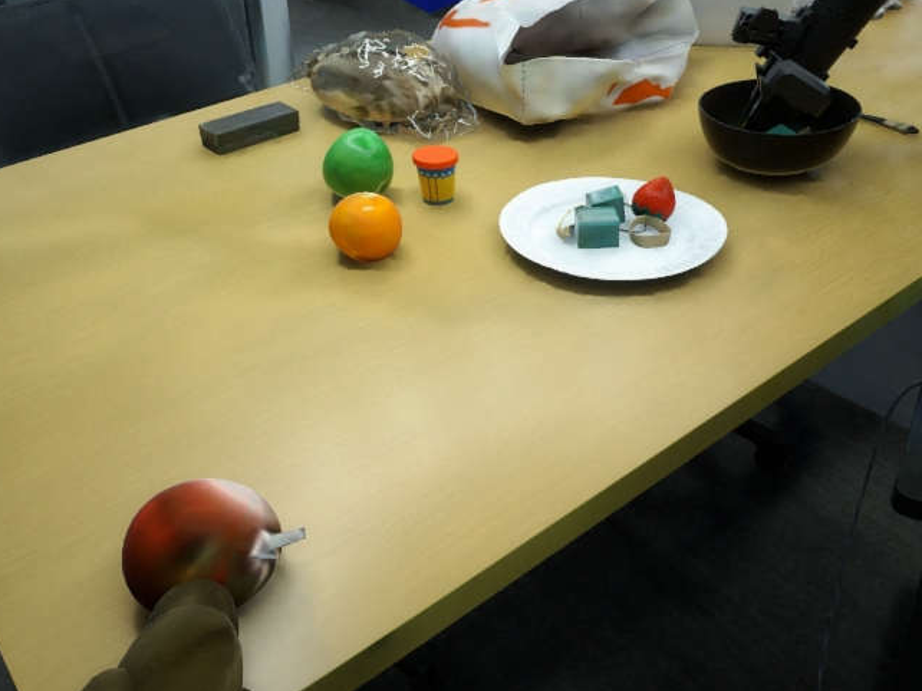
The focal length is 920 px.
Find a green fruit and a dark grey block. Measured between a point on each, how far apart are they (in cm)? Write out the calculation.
Green fruit: at (354, 152), depth ≈ 101.6 cm
Dark grey block: at (243, 128), depth ≈ 120.7 cm
Difference across the image ≈ 16.3 cm
Depth difference = 120.7 − 101.6 = 19.1 cm
Straight-line distance = √(difference across the image² + depth difference²) = √(16.3² + 19.1²) = 25.1 cm
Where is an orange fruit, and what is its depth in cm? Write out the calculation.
Position in the image: (369, 221)
Opposite edges: (329, 227), (401, 227)
Apparent size = 401 − 329 = 72 px
True size ≈ 7.3 cm
Depth = focal length × true size ÷ apparent size = 920 × 7.3 ÷ 72 = 93.3 cm
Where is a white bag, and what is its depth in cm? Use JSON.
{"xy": [598, 55], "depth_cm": 141.0}
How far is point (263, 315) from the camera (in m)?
0.874
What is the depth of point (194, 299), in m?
0.907
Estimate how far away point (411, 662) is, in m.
1.435
